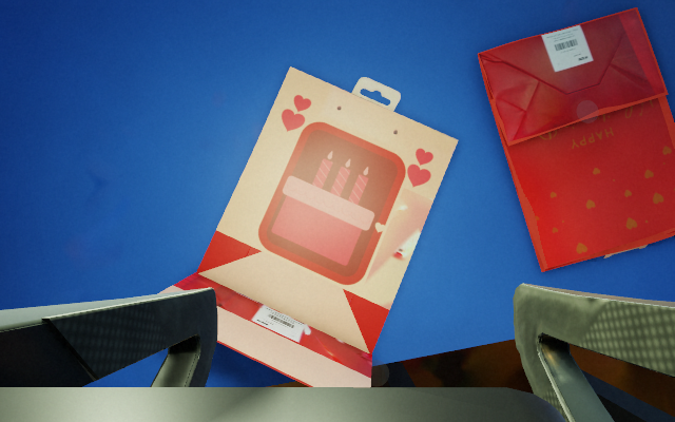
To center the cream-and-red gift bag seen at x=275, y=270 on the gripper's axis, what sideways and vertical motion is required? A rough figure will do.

7 cm left, then 12 cm down

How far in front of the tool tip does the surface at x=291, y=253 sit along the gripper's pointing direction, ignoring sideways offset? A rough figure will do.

30 cm

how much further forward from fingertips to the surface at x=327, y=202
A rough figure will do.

32 cm

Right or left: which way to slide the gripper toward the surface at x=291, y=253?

left

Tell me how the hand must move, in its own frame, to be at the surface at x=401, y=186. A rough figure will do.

6 cm right, then 4 cm down, then 33 cm forward

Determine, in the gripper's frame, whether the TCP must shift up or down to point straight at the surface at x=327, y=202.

down

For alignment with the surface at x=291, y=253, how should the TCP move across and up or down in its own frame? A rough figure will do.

5 cm left, then 10 cm down

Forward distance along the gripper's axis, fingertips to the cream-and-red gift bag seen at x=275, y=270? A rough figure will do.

30 cm

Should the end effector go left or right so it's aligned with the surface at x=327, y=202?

left

